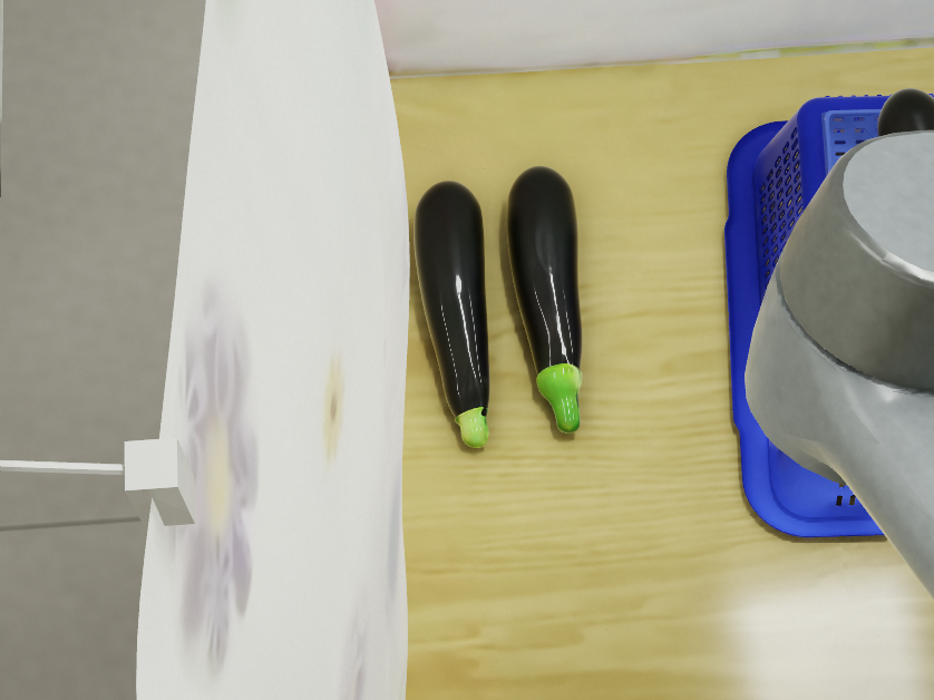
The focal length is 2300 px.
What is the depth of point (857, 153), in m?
0.799
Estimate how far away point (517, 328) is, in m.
1.372
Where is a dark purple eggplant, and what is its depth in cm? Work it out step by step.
Position in the image: (529, 241)
Endpoints: (539, 166), (549, 403)
Apparent span = sqrt((549 - 539)^2 + (403 - 166)^2) = 237 px
Actual span ≈ 14.5 cm
Distance = focal length * actual span / apparent span = 2300 * 14.5 / 237 = 140.7 cm
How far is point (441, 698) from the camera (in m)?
1.290
